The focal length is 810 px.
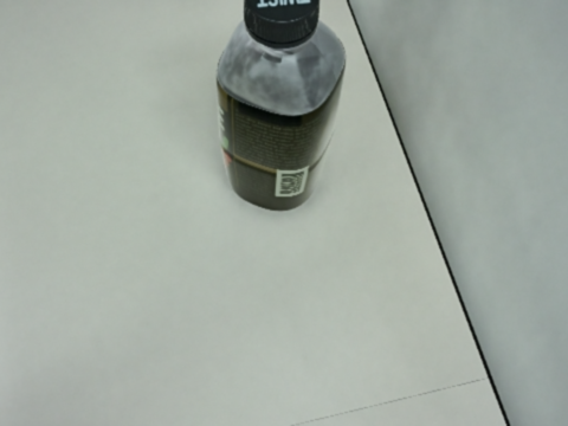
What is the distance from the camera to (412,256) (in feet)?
1.723

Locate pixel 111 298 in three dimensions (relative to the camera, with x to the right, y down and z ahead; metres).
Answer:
(-0.108, 0.054, 0.503)

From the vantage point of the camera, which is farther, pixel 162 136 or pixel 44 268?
pixel 162 136

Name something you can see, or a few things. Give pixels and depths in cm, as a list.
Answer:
- dark bottle (279, 169): 47.6 cm

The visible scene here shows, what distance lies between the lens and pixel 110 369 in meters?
0.482

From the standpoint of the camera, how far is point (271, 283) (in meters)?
0.512

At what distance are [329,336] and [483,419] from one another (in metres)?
0.101

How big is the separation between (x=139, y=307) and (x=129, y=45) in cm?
20.7

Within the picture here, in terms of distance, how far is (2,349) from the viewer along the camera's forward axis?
484 mm

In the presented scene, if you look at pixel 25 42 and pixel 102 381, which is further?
pixel 25 42

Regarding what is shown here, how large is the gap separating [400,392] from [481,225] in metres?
0.110

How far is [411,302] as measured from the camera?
0.510 metres

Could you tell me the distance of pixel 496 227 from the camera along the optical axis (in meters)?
0.441

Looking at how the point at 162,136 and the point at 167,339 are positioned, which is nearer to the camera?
the point at 167,339

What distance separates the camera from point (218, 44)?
23.61 inches

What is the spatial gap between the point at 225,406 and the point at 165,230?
123 mm

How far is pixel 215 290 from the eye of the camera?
0.508 m

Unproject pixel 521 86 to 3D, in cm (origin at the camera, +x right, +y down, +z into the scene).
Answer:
(11.0, -5.9, 38.0)
